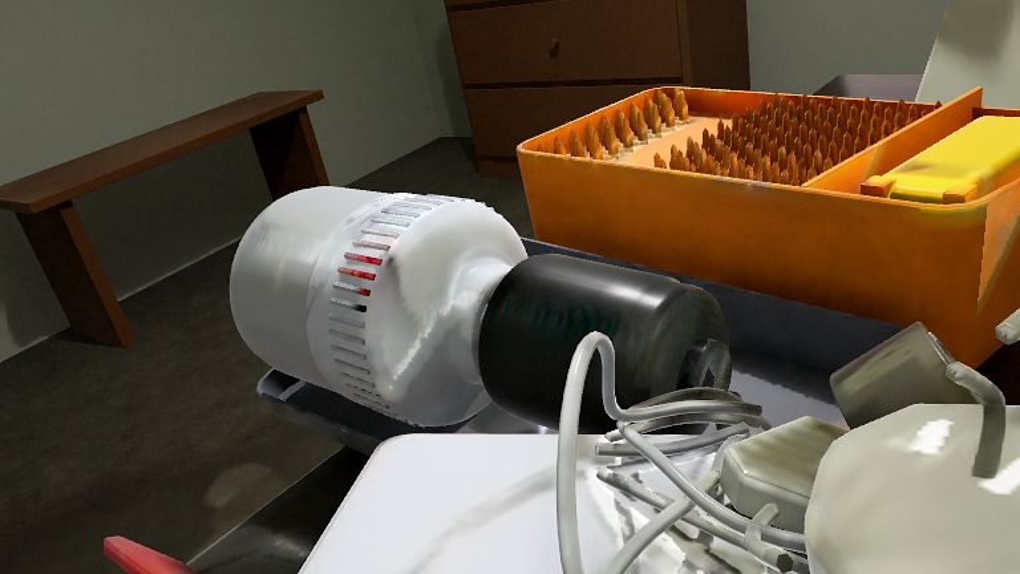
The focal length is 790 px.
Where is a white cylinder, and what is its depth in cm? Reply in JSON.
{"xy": [379, 282], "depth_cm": 17.7}
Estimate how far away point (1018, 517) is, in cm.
6.9
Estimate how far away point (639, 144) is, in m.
0.293
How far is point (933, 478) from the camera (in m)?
0.077
